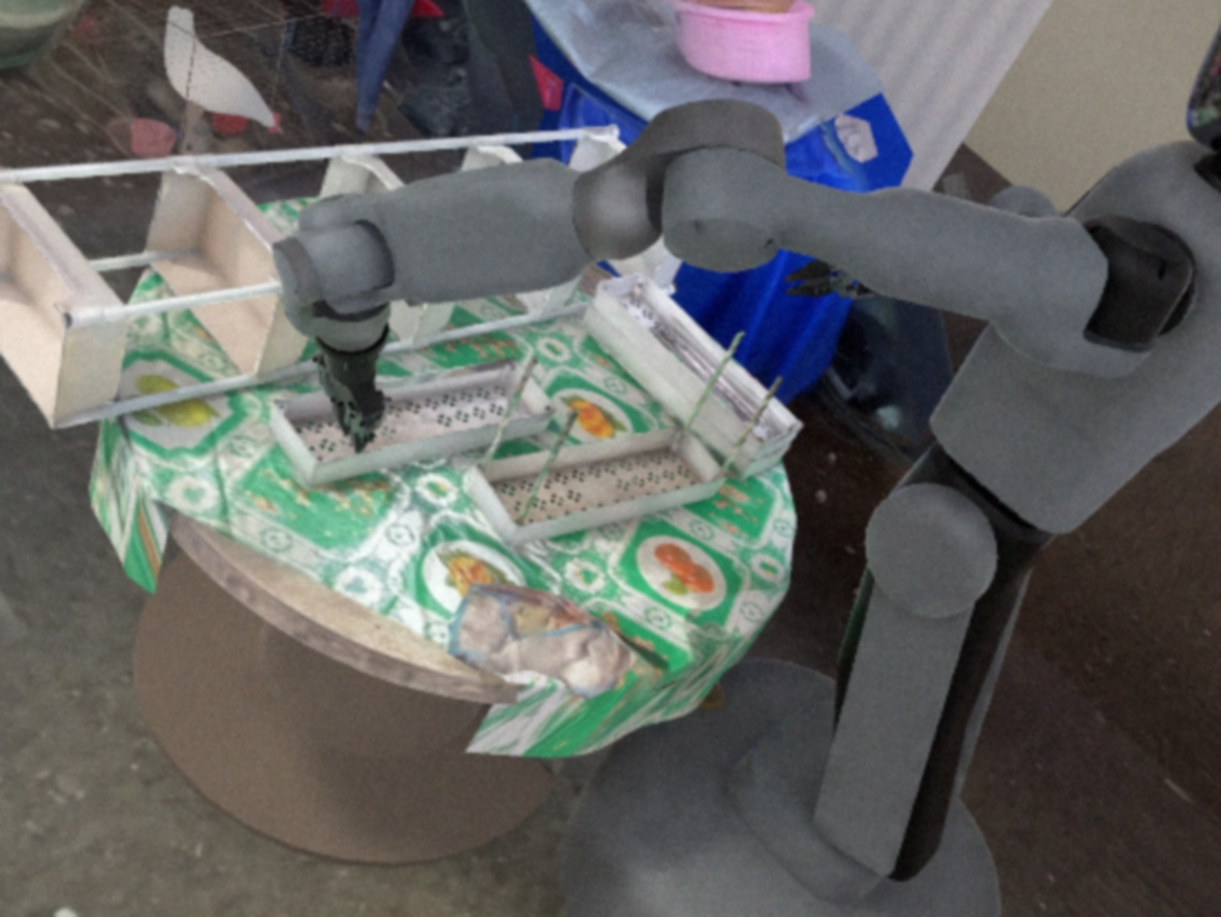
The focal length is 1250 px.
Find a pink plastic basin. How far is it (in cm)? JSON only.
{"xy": [786, 43], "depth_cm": 227.8}
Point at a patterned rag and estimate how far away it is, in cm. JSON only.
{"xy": [598, 656], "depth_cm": 132.5}
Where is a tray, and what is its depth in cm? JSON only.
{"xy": [642, 343], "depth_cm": 172.0}
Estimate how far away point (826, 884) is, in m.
1.551
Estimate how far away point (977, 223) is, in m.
0.968
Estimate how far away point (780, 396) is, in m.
2.720
